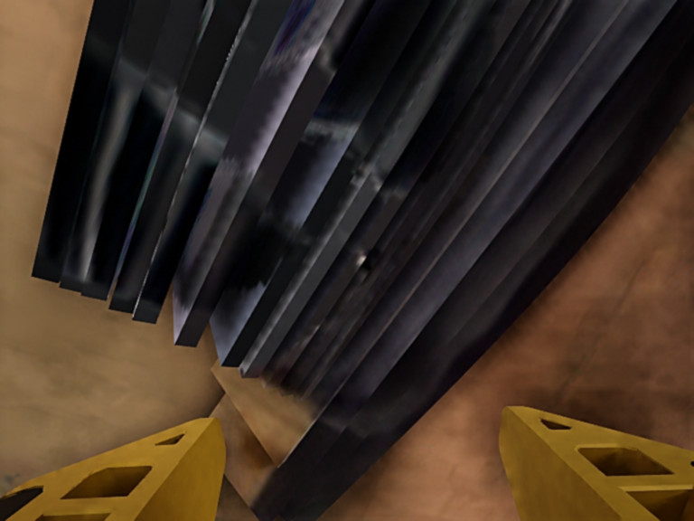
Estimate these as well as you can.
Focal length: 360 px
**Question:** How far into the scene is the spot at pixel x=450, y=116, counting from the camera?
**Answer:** 61 mm

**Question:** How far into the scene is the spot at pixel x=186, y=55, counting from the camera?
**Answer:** 49 mm

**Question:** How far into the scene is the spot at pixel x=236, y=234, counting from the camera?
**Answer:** 56 mm

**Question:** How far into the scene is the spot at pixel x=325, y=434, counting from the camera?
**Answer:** 91 mm

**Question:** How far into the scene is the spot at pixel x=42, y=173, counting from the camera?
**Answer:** 83 mm

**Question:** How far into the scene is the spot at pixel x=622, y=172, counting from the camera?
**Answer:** 92 mm

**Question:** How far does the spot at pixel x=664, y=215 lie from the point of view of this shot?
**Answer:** 104 mm

